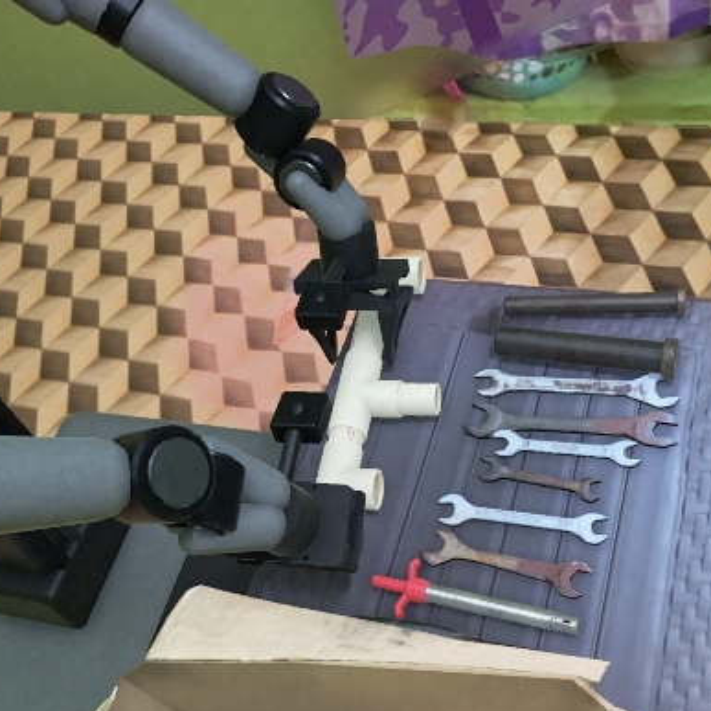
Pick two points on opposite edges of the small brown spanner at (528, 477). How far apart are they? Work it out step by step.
Physical size ≈ 9.0 cm
Edges: (491, 470), (589, 489)
Apparent size = √((589 − 491)² + (489 − 470)²) = 100 px
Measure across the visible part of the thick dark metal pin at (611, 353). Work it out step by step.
Physical size ≈ 17.5 cm
Edges: (494, 345), (679, 359)
Apparent size = √((679 − 494)² + (359 − 345)²) = 186 px
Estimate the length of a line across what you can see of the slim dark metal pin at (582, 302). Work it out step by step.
Physical size ≈ 17.6 cm
Edges: (503, 303), (685, 301)
Apparent size = √((685 − 503)² + (303 − 301)²) = 182 px
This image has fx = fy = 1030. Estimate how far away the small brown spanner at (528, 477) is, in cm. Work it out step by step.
Depth = focal length × physical size ÷ apparent size = 1030 × 9.0 ÷ 100 = 92.7 cm
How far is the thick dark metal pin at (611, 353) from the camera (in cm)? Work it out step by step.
Depth = focal length × physical size ÷ apparent size = 1030 × 17.5 ÷ 186 = 96.9 cm
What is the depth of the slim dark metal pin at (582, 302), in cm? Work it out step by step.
Depth = focal length × physical size ÷ apparent size = 1030 × 17.6 ÷ 182 = 99.6 cm
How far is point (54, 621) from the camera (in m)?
1.20
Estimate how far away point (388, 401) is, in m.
0.98
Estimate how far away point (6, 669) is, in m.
1.20
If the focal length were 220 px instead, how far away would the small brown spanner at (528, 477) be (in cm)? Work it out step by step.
Depth = focal length × physical size ÷ apparent size = 220 × 9.0 ÷ 100 = 19.8 cm
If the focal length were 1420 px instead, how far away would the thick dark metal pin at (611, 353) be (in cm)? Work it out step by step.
Depth = focal length × physical size ÷ apparent size = 1420 × 17.5 ÷ 186 = 133.6 cm
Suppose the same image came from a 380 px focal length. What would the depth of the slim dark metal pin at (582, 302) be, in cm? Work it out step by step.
Depth = focal length × physical size ÷ apparent size = 380 × 17.6 ÷ 182 = 36.7 cm
